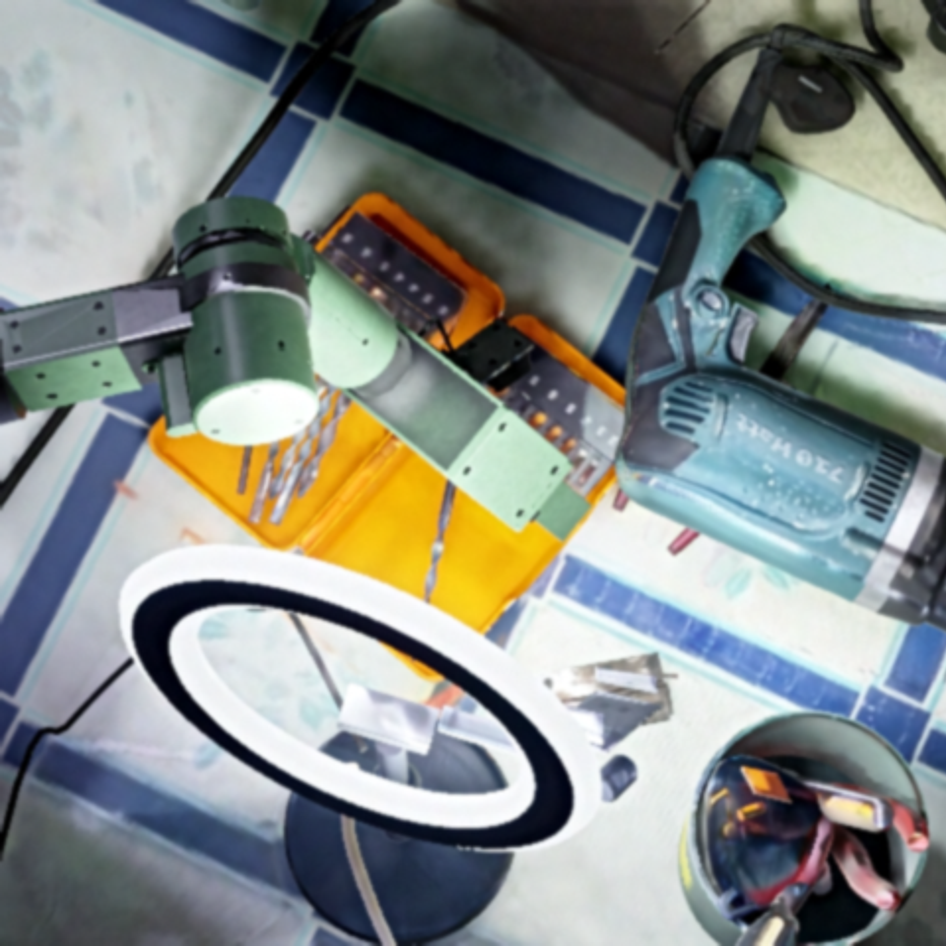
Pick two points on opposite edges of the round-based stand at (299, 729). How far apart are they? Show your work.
Actual size: about 19.9 cm
Edge pixels: (132, 655), (556, 843)
Size in the image = sqrt((556 - 132)^2 + (843 - 655)^2) = 464 px
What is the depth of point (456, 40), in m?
1.81
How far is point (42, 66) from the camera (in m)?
1.79
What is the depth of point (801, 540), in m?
1.68
